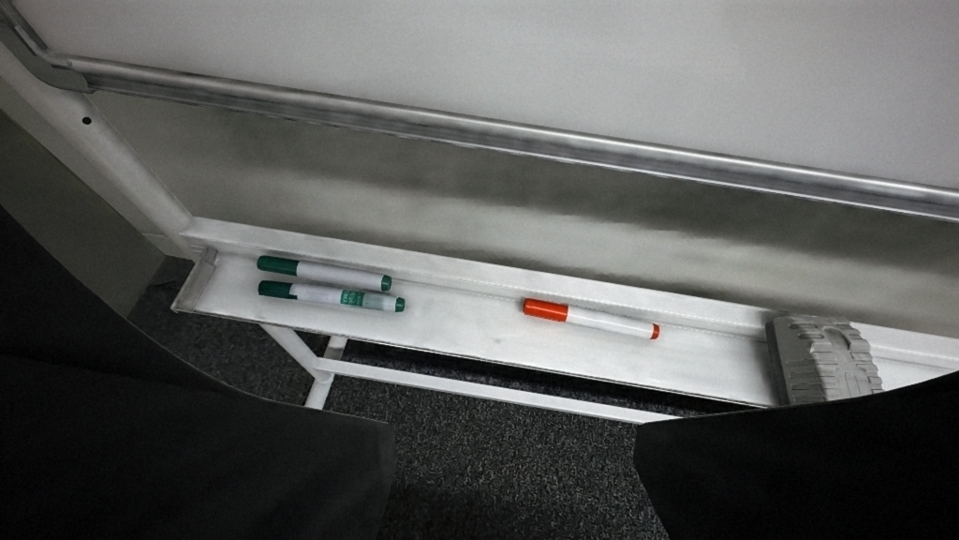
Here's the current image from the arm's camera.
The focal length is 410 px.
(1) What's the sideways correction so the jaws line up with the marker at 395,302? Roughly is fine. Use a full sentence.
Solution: The horizontal offset in the image from the tool tip to the marker at 395,302 is 9 centimeters to the left.
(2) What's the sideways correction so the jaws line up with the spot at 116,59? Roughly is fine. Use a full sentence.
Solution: The horizontal offset in the image from the tool tip to the spot at 116,59 is 22 centimeters to the left.
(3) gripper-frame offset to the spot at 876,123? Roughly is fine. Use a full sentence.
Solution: In the gripper's own frame, the offset from the fingertips to the spot at 876,123 is 18 centimeters to the right, 8 centimeters up and 13 centimeters forward.
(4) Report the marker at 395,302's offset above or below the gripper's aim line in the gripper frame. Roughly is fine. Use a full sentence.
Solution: The TCP, moving up or down in the end effector's frame to center on the marker at 395,302, needs to go 9 centimeters down.
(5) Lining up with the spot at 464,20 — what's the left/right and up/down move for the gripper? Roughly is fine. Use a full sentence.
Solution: Relative to where the gripper currently aims, the spot at 464,20 lies 2 centimeters to the left and 12 centimeters up.
